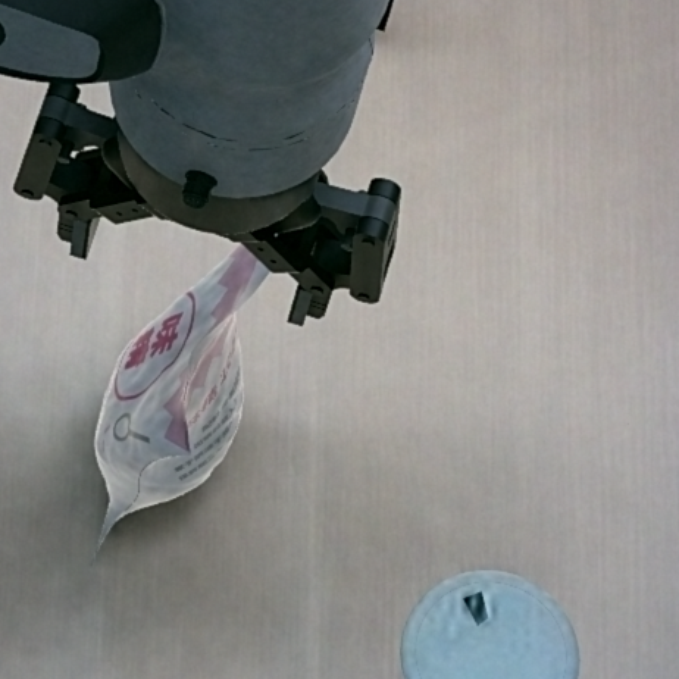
Q1. i need the depth for the surface at [53, 175]
Answer in a sentence.
A1. Its depth is about 1.34 m.

Q2. How far away from the viewer does the surface at [213, 475] sit? Tell me briefly.
A2. About 1.54 m from the camera.

Q3. Range to the surface at [87, 450]? Tell me briefly.
A3. 1.54 m from the camera.

Q4. Depth of the surface at [454, 119] from the viewer? Tell me briefly.
A4. Close to 1.62 m.

Q5. the surface at [50, 18] further from lens than the surface at [443, 100]
True or false?
A5. False.

Q6. Camera-to-surface at [634, 518] range? Tell me briefly.
A6. Maybe 1.55 m.

Q7. What's the distance between the surface at [53, 175] and the surface at [50, 18]? Tell me briefly.
A7. approx 0.24 m

Q8. distance between the surface at [634, 518] and the surface at [213, 475]? Tell me briefly.
A8. approx 0.19 m

